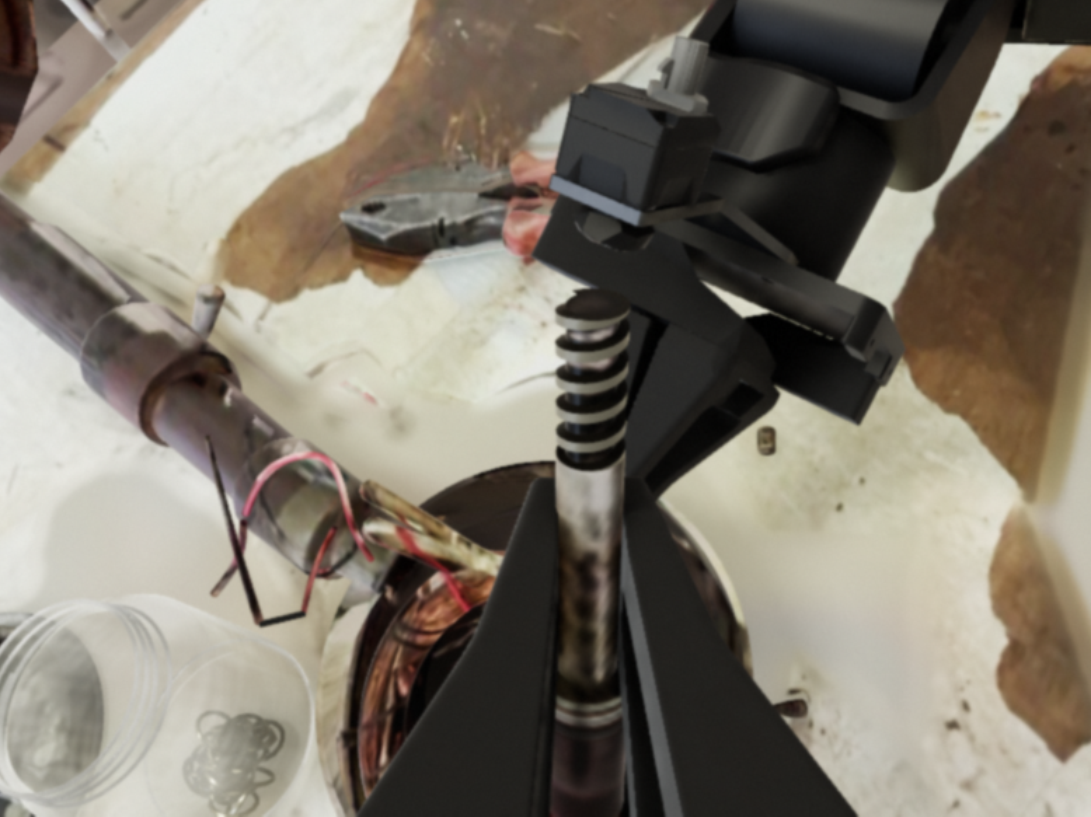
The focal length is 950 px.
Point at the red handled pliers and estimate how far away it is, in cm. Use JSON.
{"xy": [449, 213], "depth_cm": 47.4}
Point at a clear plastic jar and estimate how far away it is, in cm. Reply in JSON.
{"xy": [198, 733], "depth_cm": 30.9}
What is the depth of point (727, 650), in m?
0.094
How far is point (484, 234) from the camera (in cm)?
46.2
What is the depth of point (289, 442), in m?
0.372
